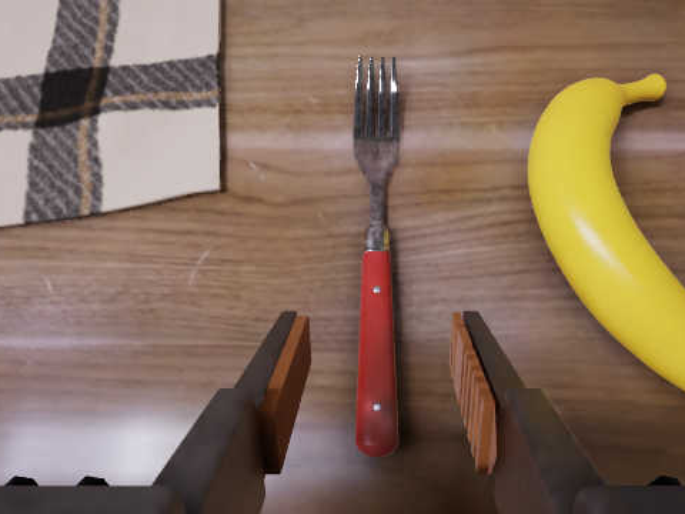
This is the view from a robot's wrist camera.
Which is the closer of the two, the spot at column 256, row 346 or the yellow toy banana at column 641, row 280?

the yellow toy banana at column 641, row 280

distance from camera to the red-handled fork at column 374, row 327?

185 millimetres

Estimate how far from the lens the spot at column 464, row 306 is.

200 millimetres

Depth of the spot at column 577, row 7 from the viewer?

259 millimetres

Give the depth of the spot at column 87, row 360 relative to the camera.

205 millimetres

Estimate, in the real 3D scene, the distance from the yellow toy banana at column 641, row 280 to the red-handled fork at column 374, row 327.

110 millimetres

